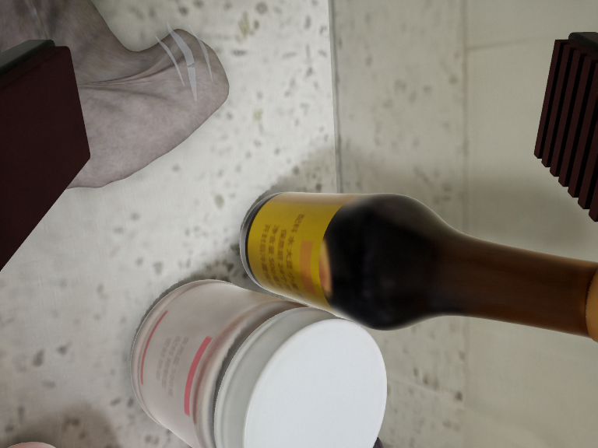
<question>Would the hand remain short of the dark sauce bottle at (348, 274) following a 0.06 m forward move along its axis?</question>
<answer>yes</answer>
<question>Give the horizontal offset in the image from the fingertips to the dark sauce bottle at (348, 274). Tell me briefly.</question>
<answer>Close to 0.02 m right.</answer>
<question>What is the vertical displacement of the dark sauce bottle at (348, 274) from the gripper axis in the gripper frame? Tell me briefly.</question>
<answer>Just 0.13 m down.</answer>
<question>Which way should you move, and how far in each direction, so you point directly at the spot at (384, 402)? Answer in a sentence.</question>
<answer>0.04 m right and 0.20 m down should do it.</answer>
<question>how much do we shift the wrist sideways to center the fingers on the spot at (368, 377)
Tell me briefly.</question>
<answer>Maybe 0.03 m right.</answer>
<question>would 0.2 m of forward travel leave the gripper short of the spot at (384, 402)</question>
<answer>no</answer>
<question>Report the distance the spot at (368, 377) lies ahead of the fingertips along the gripper's heading. Tell me briefly.</question>
<answer>0.11 m in the pointing direction.</answer>
